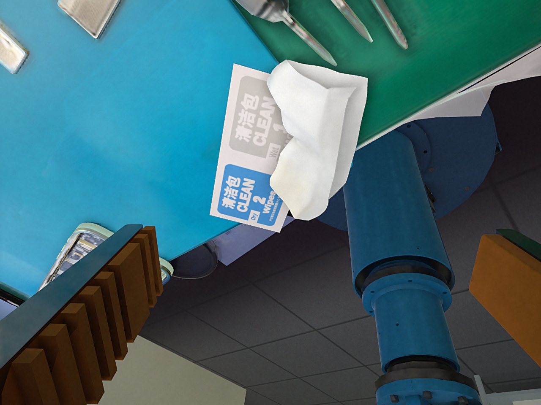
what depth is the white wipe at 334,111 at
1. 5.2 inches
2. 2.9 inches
1
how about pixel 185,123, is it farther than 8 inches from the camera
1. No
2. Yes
1
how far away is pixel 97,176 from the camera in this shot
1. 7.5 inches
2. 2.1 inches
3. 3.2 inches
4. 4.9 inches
1
